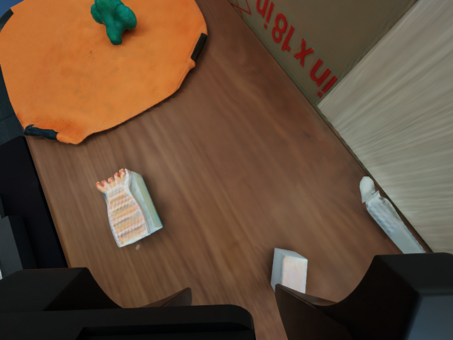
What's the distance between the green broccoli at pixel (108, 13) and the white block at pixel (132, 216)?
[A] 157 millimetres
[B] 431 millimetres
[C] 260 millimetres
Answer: C
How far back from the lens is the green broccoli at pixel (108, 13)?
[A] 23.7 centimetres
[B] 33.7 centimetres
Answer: A
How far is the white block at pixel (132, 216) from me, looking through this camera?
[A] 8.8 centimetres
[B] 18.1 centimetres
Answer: B
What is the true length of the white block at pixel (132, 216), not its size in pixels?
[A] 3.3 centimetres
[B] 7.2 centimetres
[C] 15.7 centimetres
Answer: B
